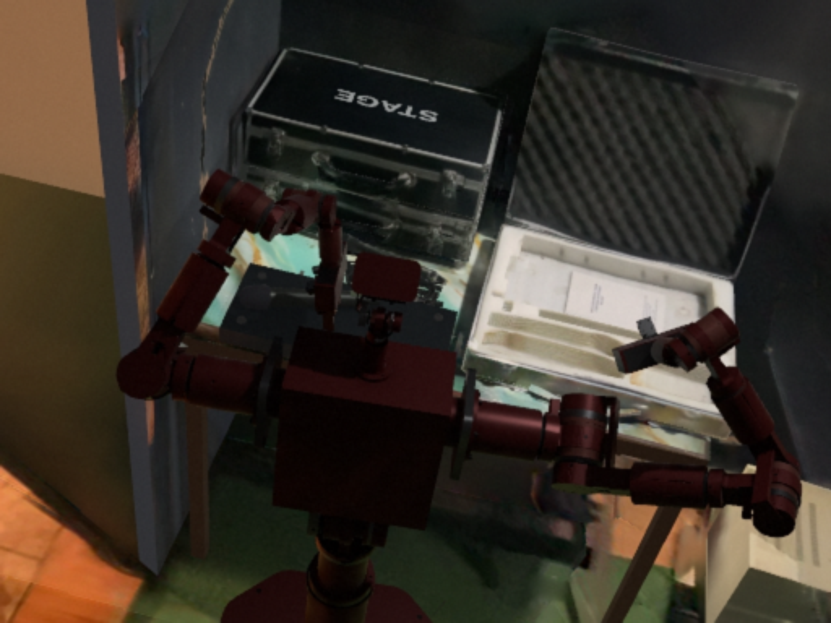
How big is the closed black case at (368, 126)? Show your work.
True span ~ 58.7 cm
Endpoints: (250, 99), (493, 156)
Span in the image = sqrt((493 - 250)**2 + (156 - 99)**2) = 250 px
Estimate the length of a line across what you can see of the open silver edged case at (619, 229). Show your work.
True span ~ 59.7 cm
Endpoints: (508, 203), (744, 258)
Span in the image = sqrt((744 - 508)**2 + (258 - 203)**2) = 242 px
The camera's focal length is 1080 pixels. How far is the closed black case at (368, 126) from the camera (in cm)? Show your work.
Distance = focal length * true span / span in the image = 1080 * 58.7 / 250 = 253.6 cm
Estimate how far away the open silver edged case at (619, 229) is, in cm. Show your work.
Distance = focal length * true span / span in the image = 1080 * 59.7 / 242 = 266.4 cm
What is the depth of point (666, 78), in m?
2.51
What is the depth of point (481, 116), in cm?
261.9
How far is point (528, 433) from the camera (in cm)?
187.5
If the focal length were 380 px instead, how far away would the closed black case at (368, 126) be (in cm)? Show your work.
Distance = focal length * true span / span in the image = 380 * 58.7 / 250 = 89.2 cm
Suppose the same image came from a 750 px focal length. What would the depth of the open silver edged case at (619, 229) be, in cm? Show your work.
Distance = focal length * true span / span in the image = 750 * 59.7 / 242 = 185.0 cm
